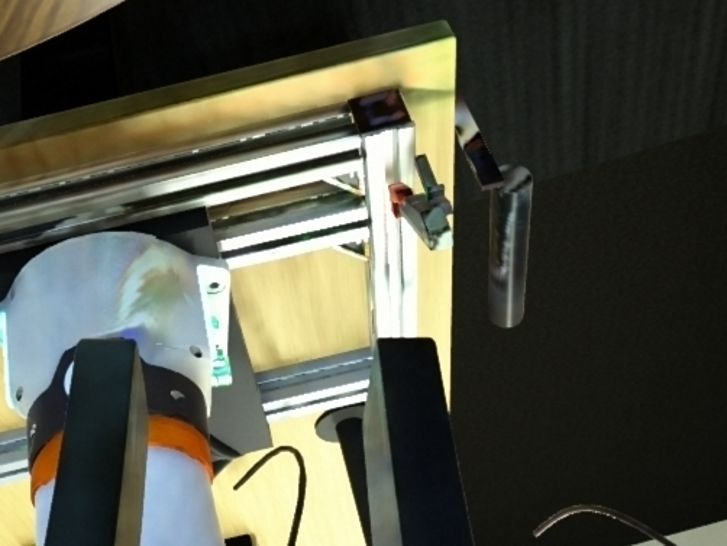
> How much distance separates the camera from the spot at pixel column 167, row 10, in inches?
60.6
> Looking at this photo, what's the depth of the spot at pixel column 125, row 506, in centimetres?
10.3
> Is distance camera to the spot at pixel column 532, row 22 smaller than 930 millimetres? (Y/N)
N
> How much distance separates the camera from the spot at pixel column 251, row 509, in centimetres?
115.9
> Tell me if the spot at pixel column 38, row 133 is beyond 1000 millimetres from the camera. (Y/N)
N
